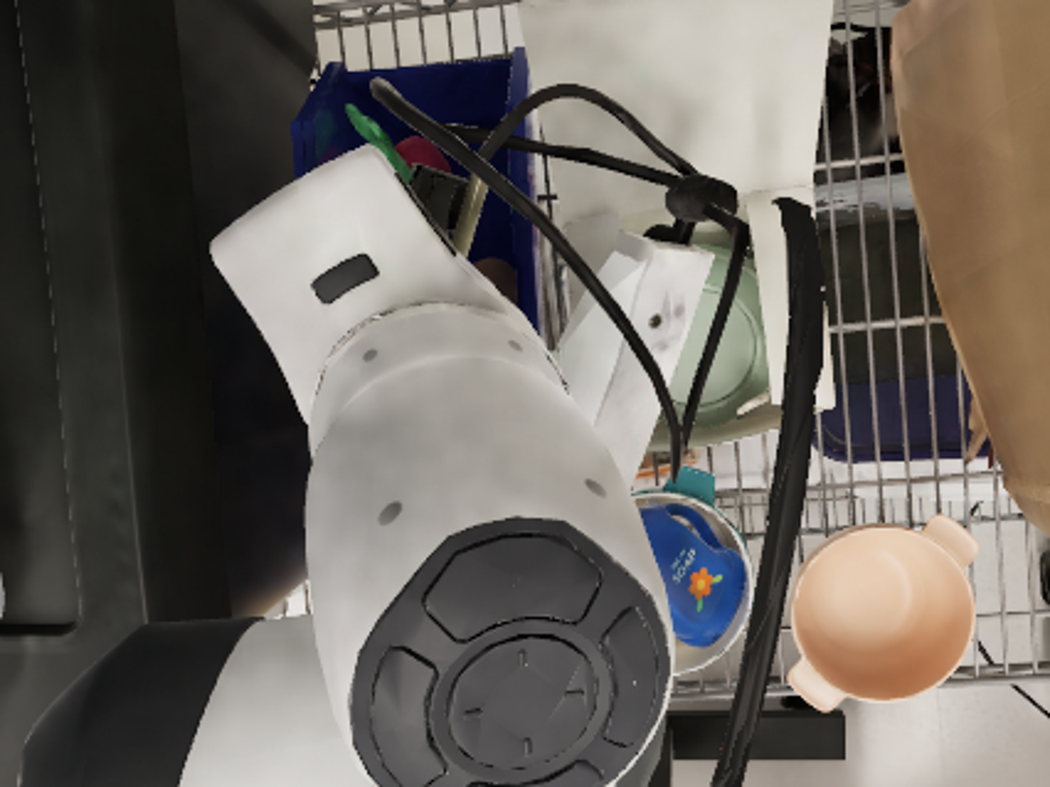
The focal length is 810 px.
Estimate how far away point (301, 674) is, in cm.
23.0
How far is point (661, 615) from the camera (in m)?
0.178
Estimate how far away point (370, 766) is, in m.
0.165
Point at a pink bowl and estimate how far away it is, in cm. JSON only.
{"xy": [846, 620], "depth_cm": 59.1}
